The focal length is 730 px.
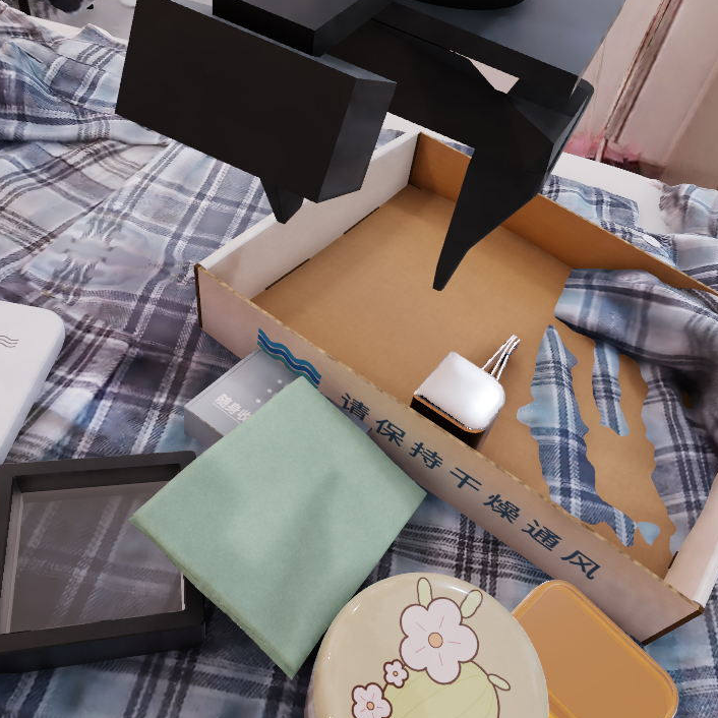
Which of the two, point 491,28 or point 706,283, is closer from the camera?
point 491,28

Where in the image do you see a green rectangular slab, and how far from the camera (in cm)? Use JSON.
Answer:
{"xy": [290, 556], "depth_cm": 25.0}

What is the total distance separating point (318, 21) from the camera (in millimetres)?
126

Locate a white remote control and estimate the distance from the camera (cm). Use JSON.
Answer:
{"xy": [6, 346], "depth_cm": 31.5}

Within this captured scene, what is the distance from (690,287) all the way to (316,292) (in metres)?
0.20

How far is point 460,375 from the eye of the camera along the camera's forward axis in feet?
0.99

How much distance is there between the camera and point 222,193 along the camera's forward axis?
43.0cm

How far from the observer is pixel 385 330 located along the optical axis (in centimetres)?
37.6

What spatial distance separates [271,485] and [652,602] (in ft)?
0.49

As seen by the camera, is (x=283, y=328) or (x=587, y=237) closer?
(x=283, y=328)

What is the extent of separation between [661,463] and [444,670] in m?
0.18

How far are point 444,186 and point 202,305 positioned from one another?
185 mm

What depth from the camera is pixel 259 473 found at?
0.869 ft

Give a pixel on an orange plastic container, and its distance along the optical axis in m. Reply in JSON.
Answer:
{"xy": [611, 705], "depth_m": 0.250}

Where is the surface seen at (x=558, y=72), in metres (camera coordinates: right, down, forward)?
(0.046, -0.066, 0.166)

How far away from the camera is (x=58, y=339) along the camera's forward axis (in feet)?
1.06

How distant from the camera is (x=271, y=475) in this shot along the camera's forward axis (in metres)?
0.27

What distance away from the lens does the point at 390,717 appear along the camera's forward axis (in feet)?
0.70

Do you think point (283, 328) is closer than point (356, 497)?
No

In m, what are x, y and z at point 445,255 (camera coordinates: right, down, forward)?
(0.028, -0.034, 0.237)
